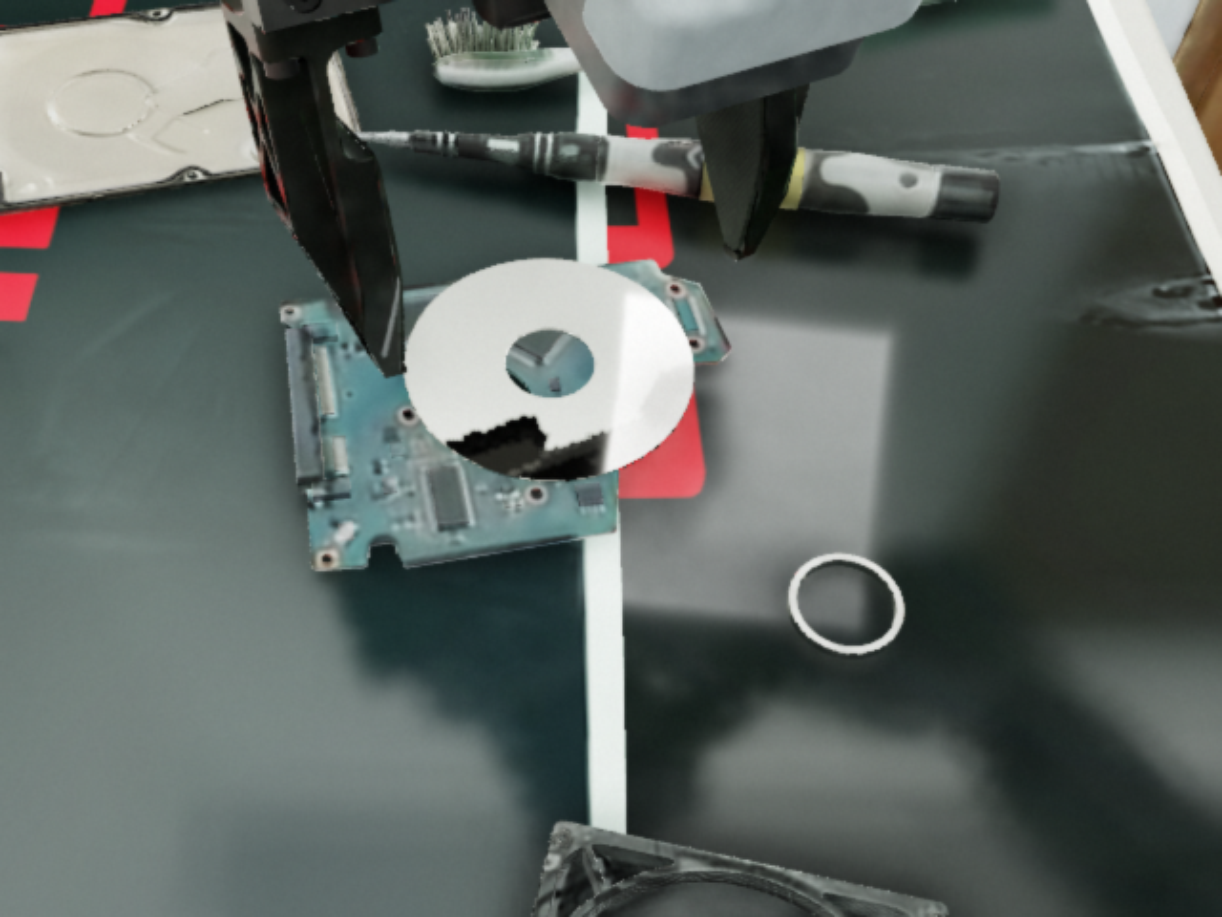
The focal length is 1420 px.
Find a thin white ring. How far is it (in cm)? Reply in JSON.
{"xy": [871, 568], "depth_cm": 29.1}
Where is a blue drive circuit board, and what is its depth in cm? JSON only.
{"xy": [356, 488], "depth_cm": 29.5}
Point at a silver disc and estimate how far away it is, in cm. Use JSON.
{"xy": [512, 300], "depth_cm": 32.8}
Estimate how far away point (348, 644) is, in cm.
27.6
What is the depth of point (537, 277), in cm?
33.3
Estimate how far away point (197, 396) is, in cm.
31.0
